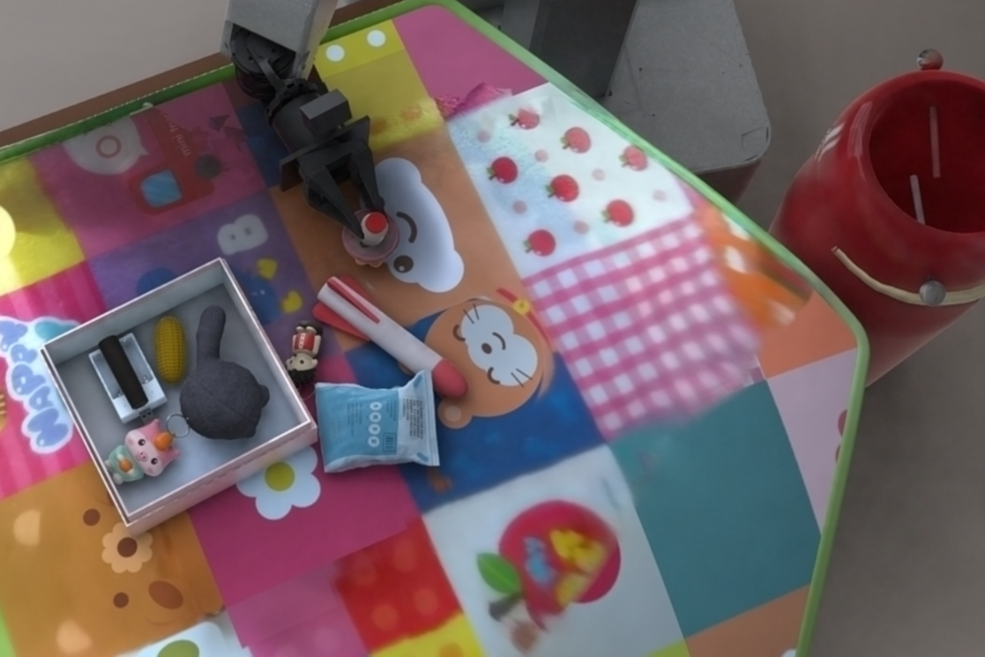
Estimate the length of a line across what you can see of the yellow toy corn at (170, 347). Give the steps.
Real span ≈ 6.7 cm
Edge pixels: (170, 316), (170, 384)
Span in pixels = 384 - 316 = 68 px
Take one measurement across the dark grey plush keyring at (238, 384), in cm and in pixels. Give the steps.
Real span ≈ 8.0 cm
Edge pixels: (193, 370), (269, 395)
Span in pixels = √((269 - 193)² + (395 - 370)²) = 80 px
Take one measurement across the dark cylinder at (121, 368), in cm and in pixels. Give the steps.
Real span ≈ 7.7 cm
Edge pixels: (105, 337), (141, 407)
Span in pixels = √((141 - 105)² + (407 - 337)²) = 79 px
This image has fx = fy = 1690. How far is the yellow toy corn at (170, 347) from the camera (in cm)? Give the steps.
Distance = focal length · real span / span in pixels = 1690 · 6.7 / 68 = 166.5 cm
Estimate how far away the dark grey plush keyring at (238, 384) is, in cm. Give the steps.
Distance = focal length · real span / span in pixels = 1690 · 8.0 / 80 = 169.0 cm
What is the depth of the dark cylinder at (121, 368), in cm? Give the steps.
Distance = focal length · real span / span in pixels = 1690 · 7.7 / 79 = 164.7 cm
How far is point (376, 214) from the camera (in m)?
1.660
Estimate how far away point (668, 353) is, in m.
1.713
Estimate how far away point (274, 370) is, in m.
1.659
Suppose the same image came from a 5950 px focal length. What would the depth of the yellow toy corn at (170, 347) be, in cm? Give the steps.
Distance = focal length · real span / span in pixels = 5950 · 6.7 / 68 = 586.2 cm
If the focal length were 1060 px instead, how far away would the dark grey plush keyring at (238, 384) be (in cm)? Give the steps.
Distance = focal length · real span / span in pixels = 1060 · 8.0 / 80 = 106.0 cm
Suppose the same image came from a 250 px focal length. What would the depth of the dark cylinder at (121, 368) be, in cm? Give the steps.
Distance = focal length · real span / span in pixels = 250 · 7.7 / 79 = 24.4 cm
